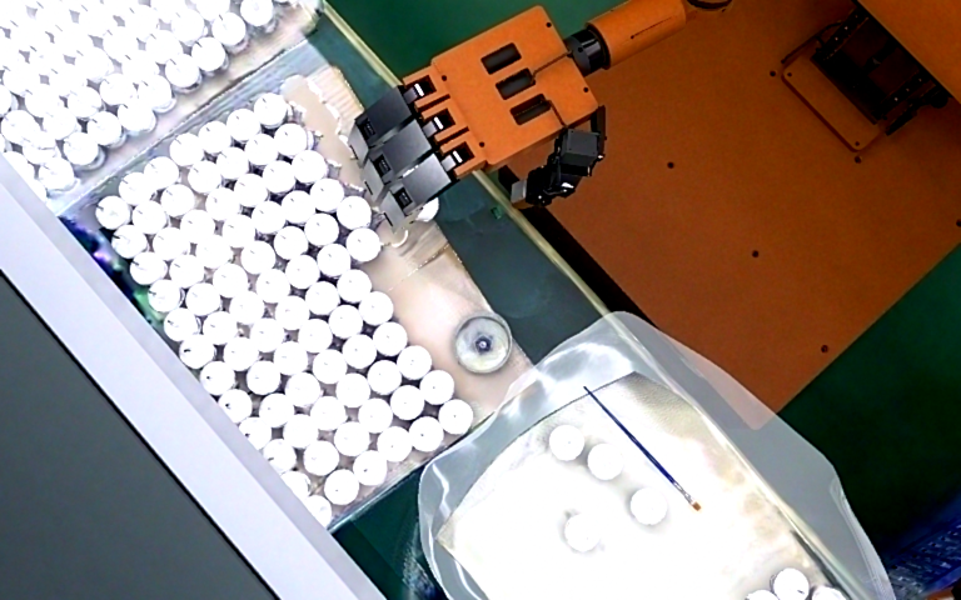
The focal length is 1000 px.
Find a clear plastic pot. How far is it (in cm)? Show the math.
Pixel: (488, 331)
Edges: (482, 311), (482, 372)
Size in pixels = 372 - 311 = 61 px
Actual size ≈ 6.5 cm
Depth = focal length · actual size / size in pixels = 1000 · 6.5 / 61 = 106.6 cm
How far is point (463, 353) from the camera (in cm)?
107.9
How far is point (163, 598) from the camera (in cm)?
65.2
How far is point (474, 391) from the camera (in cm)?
108.4
